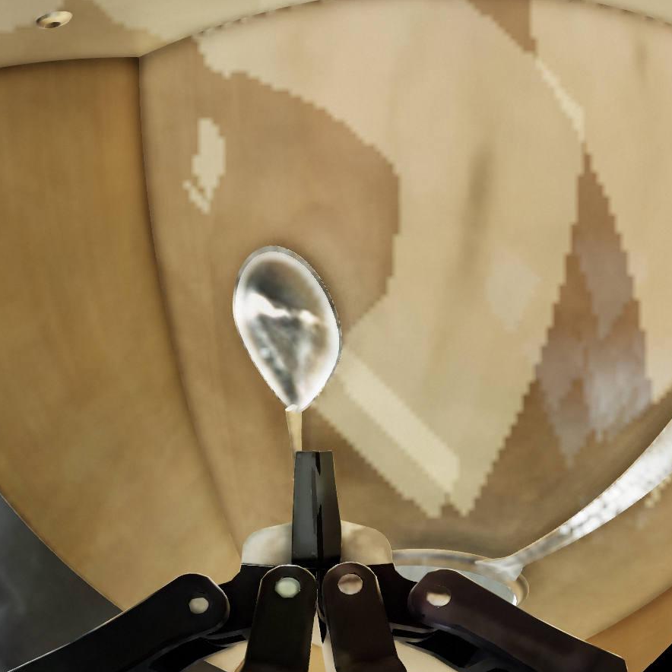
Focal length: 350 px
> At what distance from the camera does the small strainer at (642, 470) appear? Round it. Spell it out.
Six centimetres
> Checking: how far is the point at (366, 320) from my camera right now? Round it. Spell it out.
Eight centimetres
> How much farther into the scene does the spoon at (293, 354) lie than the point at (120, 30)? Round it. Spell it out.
Five centimetres
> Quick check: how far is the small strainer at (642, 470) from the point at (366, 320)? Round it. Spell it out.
Nine centimetres
